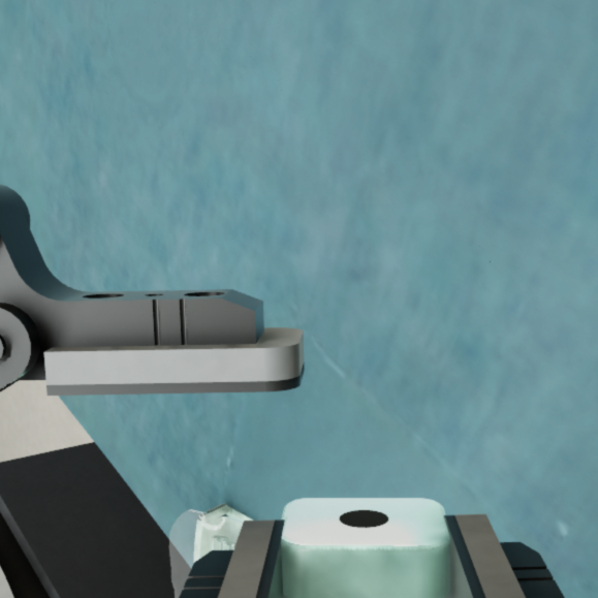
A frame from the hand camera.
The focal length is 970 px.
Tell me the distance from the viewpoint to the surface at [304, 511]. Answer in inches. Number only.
6.2

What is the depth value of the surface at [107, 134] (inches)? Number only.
17.8

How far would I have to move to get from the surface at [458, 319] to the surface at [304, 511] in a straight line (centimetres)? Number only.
16.2

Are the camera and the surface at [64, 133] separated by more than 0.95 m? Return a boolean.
false

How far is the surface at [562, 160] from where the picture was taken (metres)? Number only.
0.276

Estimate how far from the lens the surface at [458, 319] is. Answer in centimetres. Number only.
30.9

